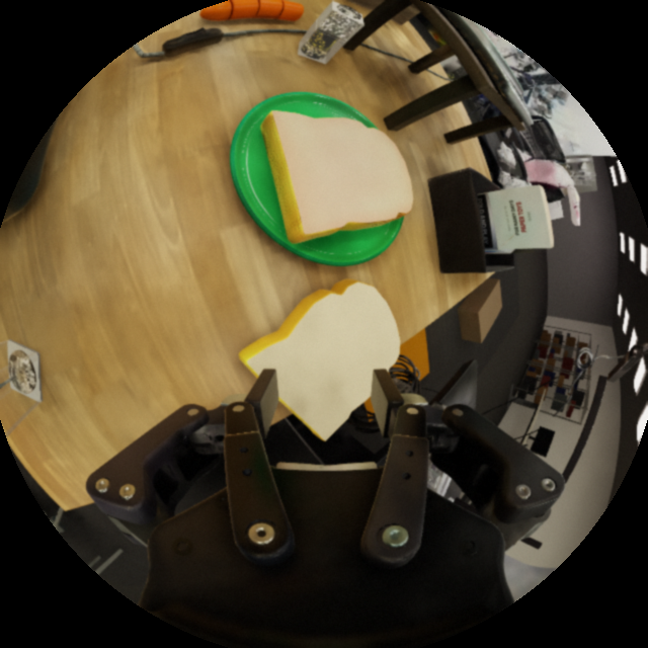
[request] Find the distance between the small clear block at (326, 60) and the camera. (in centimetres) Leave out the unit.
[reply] 14.4
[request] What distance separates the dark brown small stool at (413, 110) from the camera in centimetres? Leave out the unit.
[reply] 16.6
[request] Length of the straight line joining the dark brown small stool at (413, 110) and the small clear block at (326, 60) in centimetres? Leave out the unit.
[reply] 12.2
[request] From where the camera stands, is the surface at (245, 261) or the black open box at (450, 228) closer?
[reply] surface at (245, 261)
